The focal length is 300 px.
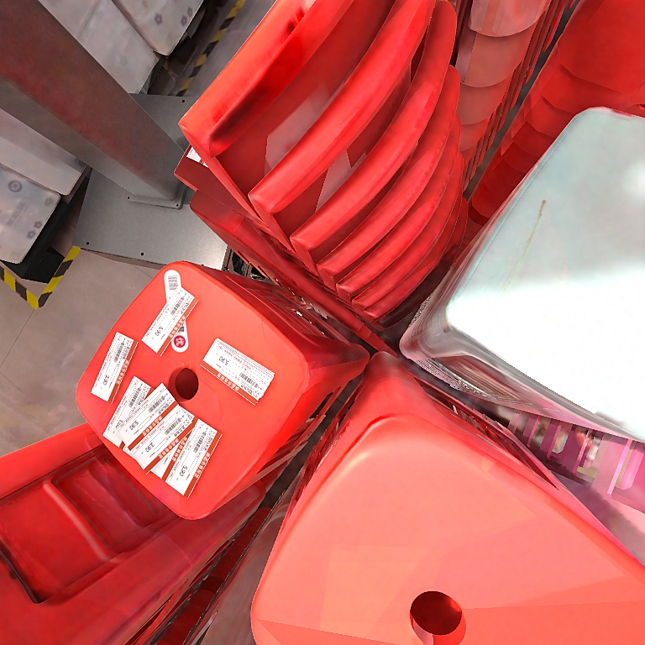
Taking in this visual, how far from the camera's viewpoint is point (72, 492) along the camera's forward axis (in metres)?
0.43

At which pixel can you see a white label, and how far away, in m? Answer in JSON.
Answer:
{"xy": [176, 423], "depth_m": 0.393}

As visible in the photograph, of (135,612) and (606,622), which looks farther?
(135,612)

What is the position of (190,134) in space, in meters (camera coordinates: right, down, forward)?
(-0.095, -0.134, 0.213)

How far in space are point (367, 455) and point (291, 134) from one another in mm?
312

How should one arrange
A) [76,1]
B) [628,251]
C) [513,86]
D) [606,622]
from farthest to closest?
[76,1], [513,86], [628,251], [606,622]

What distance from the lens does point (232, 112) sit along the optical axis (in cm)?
20.7

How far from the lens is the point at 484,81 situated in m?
0.45

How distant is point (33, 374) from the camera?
4.667 ft

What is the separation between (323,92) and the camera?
0.27 m

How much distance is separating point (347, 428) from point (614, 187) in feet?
1.37

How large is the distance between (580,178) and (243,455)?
0.53m

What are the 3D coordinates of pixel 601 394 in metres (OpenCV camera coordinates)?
(0.300, 0.077, 0.320)

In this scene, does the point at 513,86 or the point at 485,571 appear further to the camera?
the point at 513,86

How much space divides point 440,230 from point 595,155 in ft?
0.64

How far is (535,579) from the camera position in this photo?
242 millimetres

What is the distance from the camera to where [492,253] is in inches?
14.26

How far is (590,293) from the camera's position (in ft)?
1.10

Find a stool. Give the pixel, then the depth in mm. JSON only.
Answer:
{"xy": [385, 522], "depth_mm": 269}
